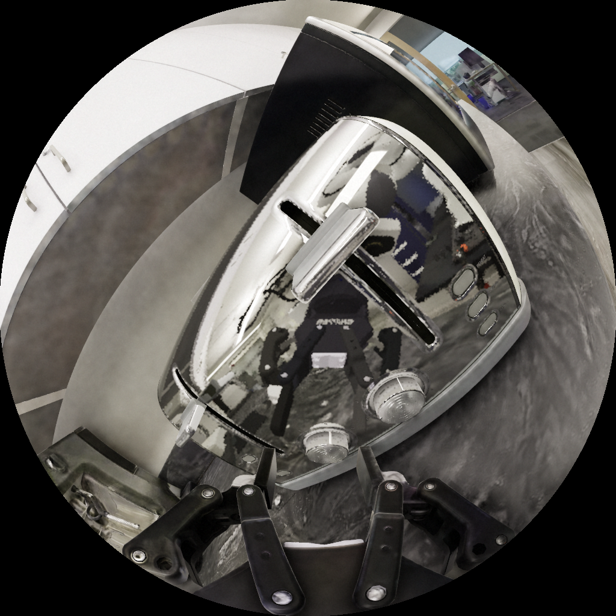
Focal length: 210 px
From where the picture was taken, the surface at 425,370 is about 9.6 centimeters away.
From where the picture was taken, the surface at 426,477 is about 9.1 centimeters away.
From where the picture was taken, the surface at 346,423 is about 11.1 centimeters away.
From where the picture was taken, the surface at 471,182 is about 21.6 centimeters away.
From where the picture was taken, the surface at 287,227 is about 8.3 centimeters away.
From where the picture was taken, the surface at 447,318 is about 8.5 centimeters away.
